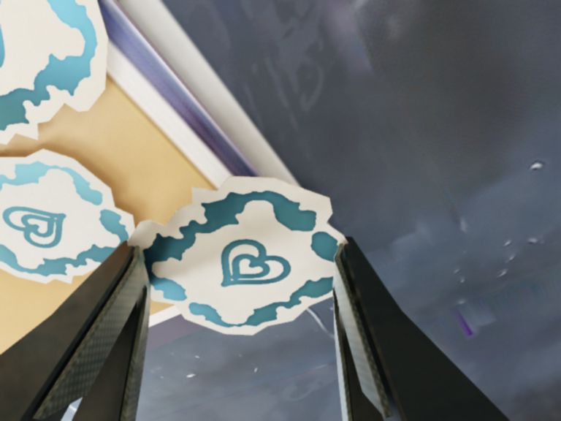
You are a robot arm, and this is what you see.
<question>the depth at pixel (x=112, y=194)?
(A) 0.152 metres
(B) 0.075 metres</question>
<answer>A</answer>
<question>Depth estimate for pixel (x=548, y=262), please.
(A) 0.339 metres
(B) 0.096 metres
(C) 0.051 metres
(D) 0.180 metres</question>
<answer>D</answer>
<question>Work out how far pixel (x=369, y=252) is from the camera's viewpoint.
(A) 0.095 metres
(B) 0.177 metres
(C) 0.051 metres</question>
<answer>B</answer>
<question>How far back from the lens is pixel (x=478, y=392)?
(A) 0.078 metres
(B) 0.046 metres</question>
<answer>A</answer>
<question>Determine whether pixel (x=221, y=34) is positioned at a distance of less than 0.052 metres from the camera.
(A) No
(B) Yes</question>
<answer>A</answer>
